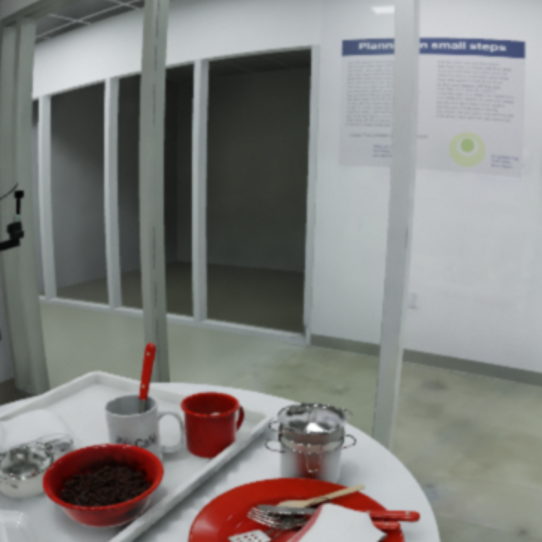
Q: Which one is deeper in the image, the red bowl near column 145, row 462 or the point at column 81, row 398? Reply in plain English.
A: That's the point at column 81, row 398.
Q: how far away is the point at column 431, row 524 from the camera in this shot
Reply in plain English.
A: Roughly 59.9 cm.
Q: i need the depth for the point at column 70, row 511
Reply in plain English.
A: About 55.5 cm from the camera.
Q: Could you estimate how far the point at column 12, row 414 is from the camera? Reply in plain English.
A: The point at column 12, row 414 sits about 86.4 cm away.
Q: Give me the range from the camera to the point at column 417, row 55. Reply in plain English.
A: That's 156.6 cm.
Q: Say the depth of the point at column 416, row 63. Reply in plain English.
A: Depth: 155.5 cm.
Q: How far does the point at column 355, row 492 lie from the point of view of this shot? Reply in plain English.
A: Depth: 64.2 cm.
